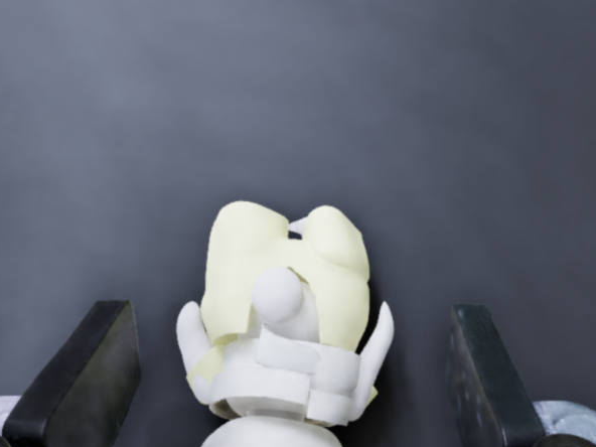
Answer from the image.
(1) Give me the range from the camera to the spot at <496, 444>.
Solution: 78 millimeters
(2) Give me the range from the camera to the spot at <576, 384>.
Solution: 128 millimeters
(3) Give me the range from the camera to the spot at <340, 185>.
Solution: 155 millimeters
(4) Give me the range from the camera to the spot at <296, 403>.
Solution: 102 millimeters
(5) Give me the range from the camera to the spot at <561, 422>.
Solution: 80 millimeters
